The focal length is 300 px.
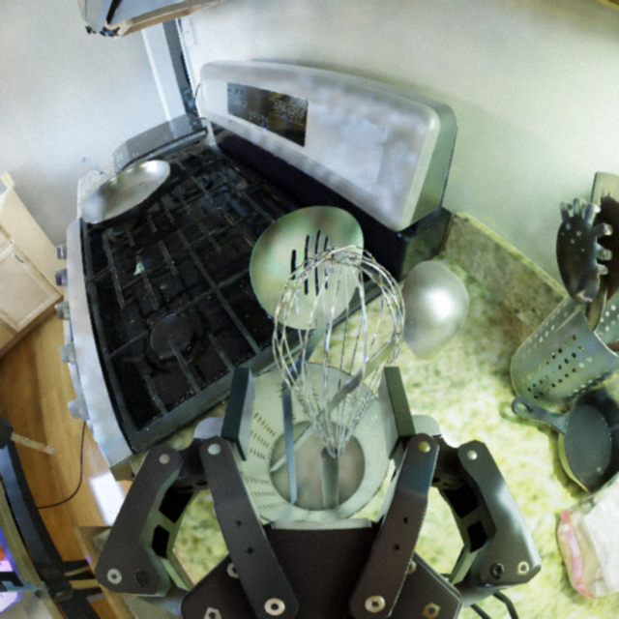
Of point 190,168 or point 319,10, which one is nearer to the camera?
point 319,10

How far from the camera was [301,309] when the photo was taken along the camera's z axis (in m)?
0.21

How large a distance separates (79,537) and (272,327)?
0.53 m

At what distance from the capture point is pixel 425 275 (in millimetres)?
192

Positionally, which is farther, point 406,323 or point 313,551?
point 406,323

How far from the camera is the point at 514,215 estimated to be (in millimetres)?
366

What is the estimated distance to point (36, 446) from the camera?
423 millimetres

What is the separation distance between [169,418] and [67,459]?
1.52 meters

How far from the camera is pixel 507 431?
0.33m

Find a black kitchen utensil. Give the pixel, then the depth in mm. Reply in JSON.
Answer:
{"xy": [583, 241], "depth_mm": 190}

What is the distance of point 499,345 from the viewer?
1.333 ft

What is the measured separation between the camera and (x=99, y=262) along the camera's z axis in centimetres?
59.7

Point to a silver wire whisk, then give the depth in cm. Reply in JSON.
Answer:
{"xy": [330, 480], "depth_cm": 25.9}

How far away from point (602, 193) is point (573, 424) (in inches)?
13.15

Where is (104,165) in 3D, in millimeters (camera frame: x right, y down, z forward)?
(-834, -586, 935)

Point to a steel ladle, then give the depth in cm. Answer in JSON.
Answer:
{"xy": [433, 309], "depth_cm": 18.2}

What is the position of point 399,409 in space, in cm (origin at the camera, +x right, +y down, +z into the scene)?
(3.6, 4.0, 11.1)

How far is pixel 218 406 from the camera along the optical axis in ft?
1.28

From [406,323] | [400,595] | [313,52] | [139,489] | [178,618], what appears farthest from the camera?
[313,52]

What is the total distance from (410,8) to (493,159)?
0.27 meters

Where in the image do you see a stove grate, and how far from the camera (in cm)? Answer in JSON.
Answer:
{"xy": [128, 425], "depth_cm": 35.3}
